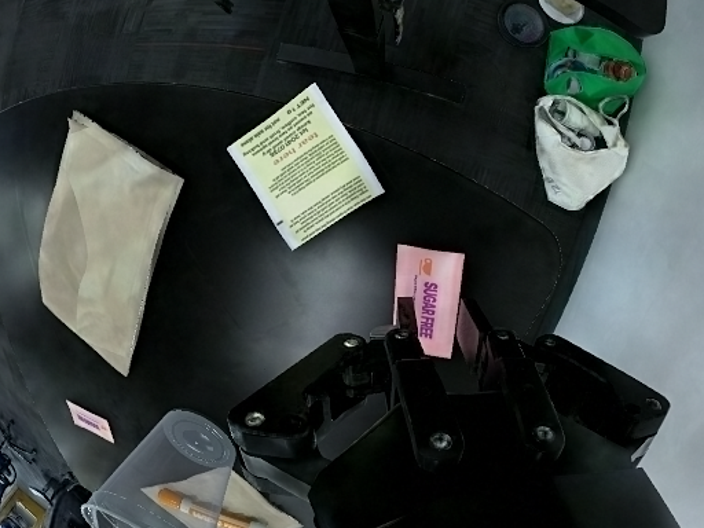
To line the gripper up with the yellow packet @ x=290, y=168, it should move 7 cm left and 7 cm up.
For the fingertips to be even with point x=215, y=252, the arm must advance 2 cm.
In the wrist view, the vertical jog that puts the tool tip in line with point x=194, y=88 is 12 cm up.
The fingertips would draw even with point x=194, y=88 after a forward move of 2 cm.
The approach depth from the fingertips to point x=272, y=264 is about 2 cm.
The planar move that aligns the end effector with the tan paper @ x=58, y=275 is 27 cm left and 1 cm up.
The sideways and vertical offset from the gripper's axis to point x=215, y=252 is 12 cm left and 3 cm up.
In the eye-in-hand camera, the up/down gap between the gripper's aim and point x=272, y=264 is 2 cm up.
